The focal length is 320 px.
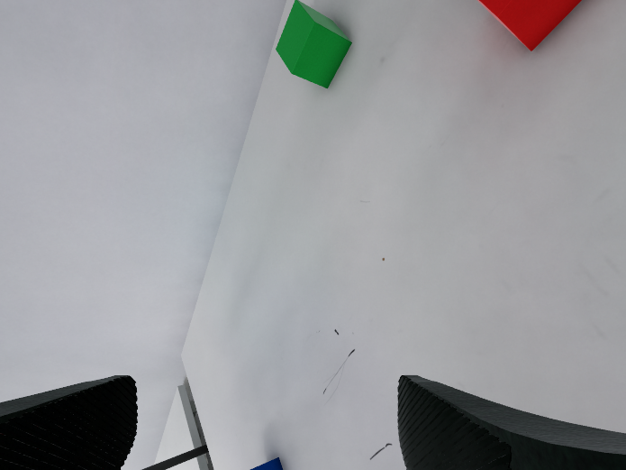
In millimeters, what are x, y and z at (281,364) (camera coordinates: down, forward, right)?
(186, 433, -44)

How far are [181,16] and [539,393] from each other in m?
0.512

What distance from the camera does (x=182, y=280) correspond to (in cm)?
65.8

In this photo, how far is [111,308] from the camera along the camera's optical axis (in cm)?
61.4

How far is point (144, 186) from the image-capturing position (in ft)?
1.670

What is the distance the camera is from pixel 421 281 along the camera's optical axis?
272 mm

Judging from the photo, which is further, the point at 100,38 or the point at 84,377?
the point at 84,377

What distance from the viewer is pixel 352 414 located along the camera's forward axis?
0.321 m

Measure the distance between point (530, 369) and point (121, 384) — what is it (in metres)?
0.234

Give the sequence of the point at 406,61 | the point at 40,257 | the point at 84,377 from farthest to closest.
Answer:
the point at 84,377
the point at 40,257
the point at 406,61

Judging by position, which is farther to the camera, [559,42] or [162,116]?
[162,116]

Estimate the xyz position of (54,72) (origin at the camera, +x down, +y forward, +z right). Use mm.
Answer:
(-175, 387, -290)

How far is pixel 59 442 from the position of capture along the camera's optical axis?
2.38 inches

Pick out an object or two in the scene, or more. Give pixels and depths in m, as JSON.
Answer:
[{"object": "green cube", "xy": [324, 49], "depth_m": 0.350}]

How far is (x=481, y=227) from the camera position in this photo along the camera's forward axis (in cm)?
23.7

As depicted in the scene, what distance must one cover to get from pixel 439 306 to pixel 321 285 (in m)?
0.149

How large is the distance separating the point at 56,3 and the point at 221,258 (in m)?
0.386

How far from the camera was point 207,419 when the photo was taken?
0.649 m
